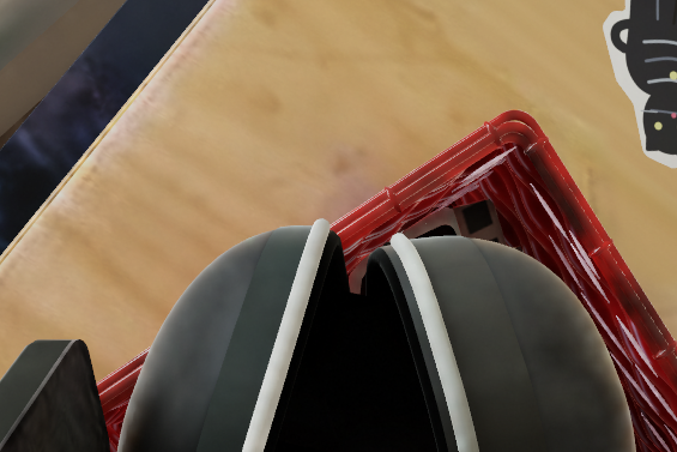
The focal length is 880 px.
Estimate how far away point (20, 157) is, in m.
0.764
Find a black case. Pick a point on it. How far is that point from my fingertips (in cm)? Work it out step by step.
Where the fingertips would meet: pixel (419, 348), depth ~ 13.2 cm
Black case: pixel (511, 385), depth ~ 10.9 cm
Ahead = object depth - fingertip depth = 10.9 - 13.2 = -2.3 cm
Right of the fingertips ~ 1.2 cm
Down from the fingertips ~ 0.2 cm
Straight-line distance = sqrt(ahead**2 + right**2 + down**2) = sqrt((-2.3)**2 + 1.2**2 + 0.2**2) = 2.6 cm
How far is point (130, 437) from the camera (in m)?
0.121
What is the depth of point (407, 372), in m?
0.144
